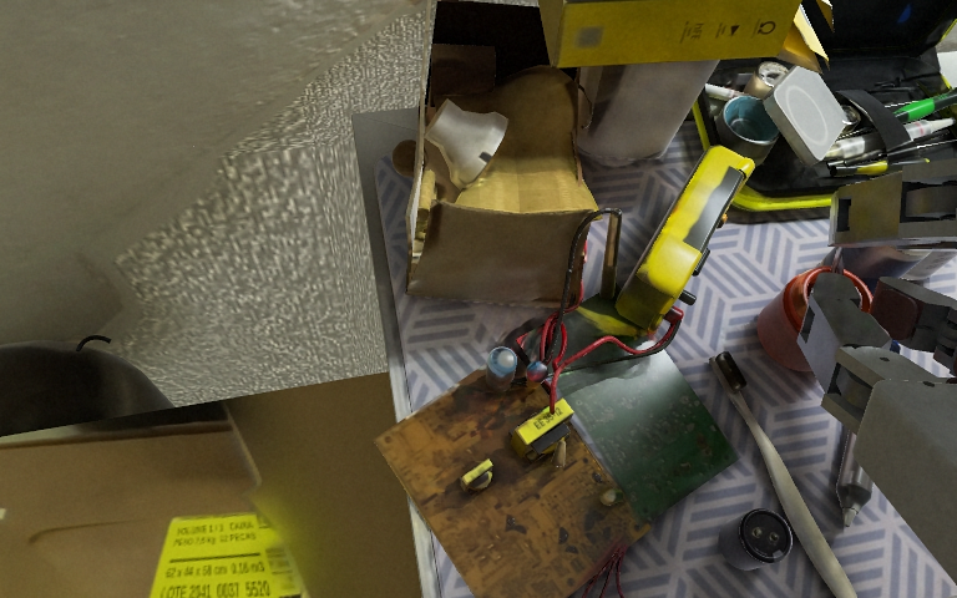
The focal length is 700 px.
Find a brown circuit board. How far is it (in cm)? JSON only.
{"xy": [490, 459], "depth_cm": 49.7}
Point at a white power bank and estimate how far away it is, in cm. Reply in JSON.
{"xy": [791, 96], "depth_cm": 60.4}
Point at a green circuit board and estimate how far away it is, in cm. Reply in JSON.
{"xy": [633, 441], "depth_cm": 50.7}
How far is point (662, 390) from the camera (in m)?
0.528
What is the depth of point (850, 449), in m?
0.507
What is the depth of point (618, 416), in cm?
51.5
